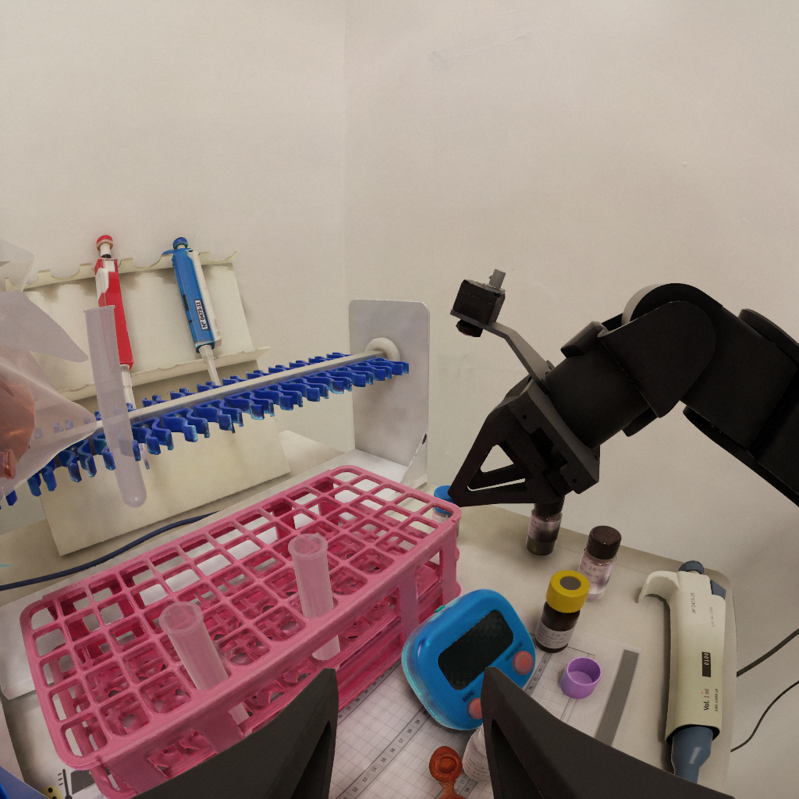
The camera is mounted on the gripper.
Q1. which way to nudge the arm for the pink tube rack near <97, 676>, left or right
Reply in plain English.
A1. Relative to the end effector, the pink tube rack near <97, 676> falls on the left.

Q2. How far must the fingertips go to be at the translucent tube near <313, 605>? [mm] Reply in plain English.
A2. Right now, the translucent tube near <313, 605> is 80 mm from the gripper tips.

Q3. How much should the claw move across and up or down to aim at the blue pipette near <197, 323>? [mm] Reply in plain English.
A3. To point right at the blue pipette near <197, 323>, I need to shift 192 mm left and 116 mm up.

Q4. image from the wrist: is it up or down to get on the pink tube rack near <97, 676>
Reply in plain English.
A4. In image space, the end effector points at the pink tube rack near <97, 676> after moving down.

Q5. What left-right shift would put the TCP in line with pixel <605, 402>? [mm] Reply in plain English.
A5. The side offset from the fingertips to pixel <605, 402> works out to 111 mm right.

Q6. Along the line the hand is pointing, how far ahead of the fingertips does the pink tube rack near <97, 676> lie? [mm] Reply in plain English.
A6. Counting only the direction the gripper points, the pink tube rack near <97, 676> is ahead of the jaw tips by 31 mm.

Q7. Is the blue timer near <454, 655> on the left or right of the gripper as seen in the photo? Reply in plain English.
A7. Relative to my fingers, the blue timer near <454, 655> is on my right.

Q8. Would the gripper have to move left or right to meet pixel <92, 588>? Reply in plain English.
A8. To grasp pixel <92, 588>, the jaws have to slide left.

